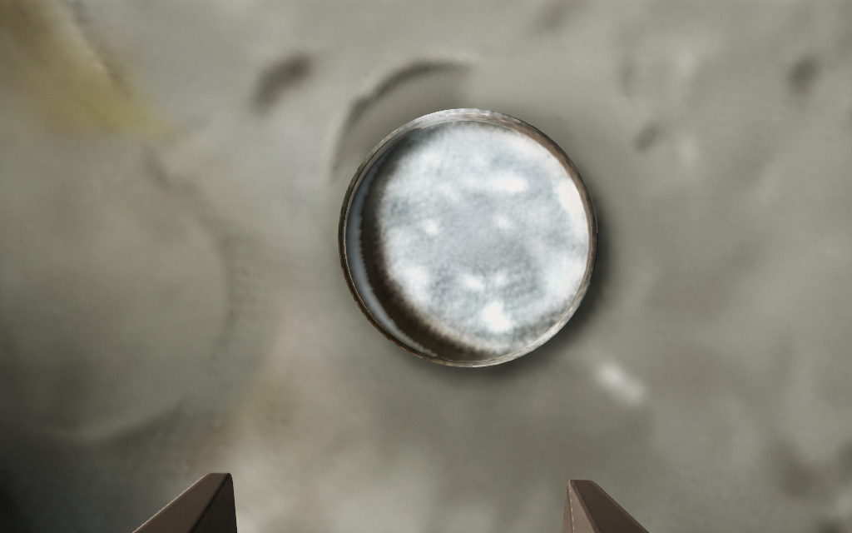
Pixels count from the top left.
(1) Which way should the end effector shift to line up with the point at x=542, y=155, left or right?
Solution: right
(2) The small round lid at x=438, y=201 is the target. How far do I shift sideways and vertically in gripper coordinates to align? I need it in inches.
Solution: right by 0.3 inches, down by 2.1 inches
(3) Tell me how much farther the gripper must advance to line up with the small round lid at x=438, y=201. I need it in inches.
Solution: about 9.0 inches
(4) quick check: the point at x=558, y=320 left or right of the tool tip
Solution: right
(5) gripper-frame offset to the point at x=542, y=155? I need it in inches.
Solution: right by 1.8 inches, down by 1.5 inches, forward by 9.4 inches
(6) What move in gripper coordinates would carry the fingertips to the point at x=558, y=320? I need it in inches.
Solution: right by 2.0 inches, down by 3.5 inches, forward by 8.0 inches
